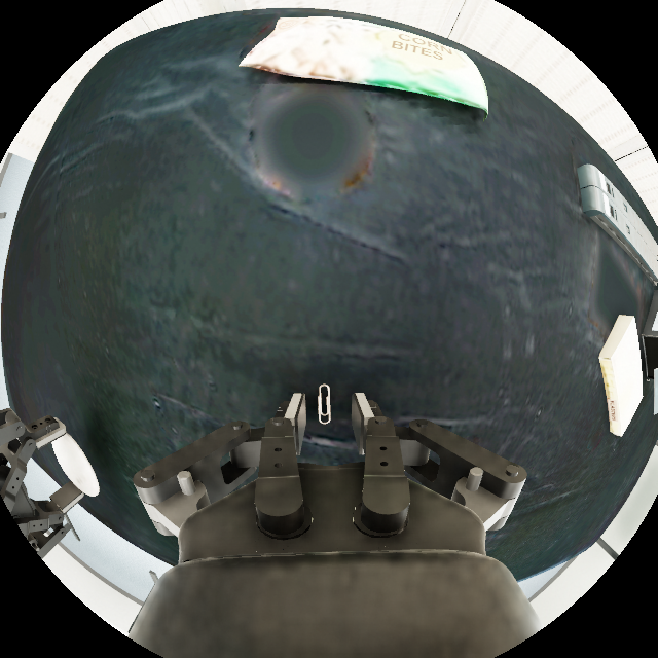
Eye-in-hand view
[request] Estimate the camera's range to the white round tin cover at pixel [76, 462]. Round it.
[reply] 5 in
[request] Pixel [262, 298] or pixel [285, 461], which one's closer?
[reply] Pixel [285, 461]
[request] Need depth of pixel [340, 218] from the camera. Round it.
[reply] 6 in
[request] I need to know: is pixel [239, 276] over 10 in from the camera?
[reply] No
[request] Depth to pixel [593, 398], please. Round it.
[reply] 6 in
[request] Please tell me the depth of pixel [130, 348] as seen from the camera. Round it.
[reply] 6 in
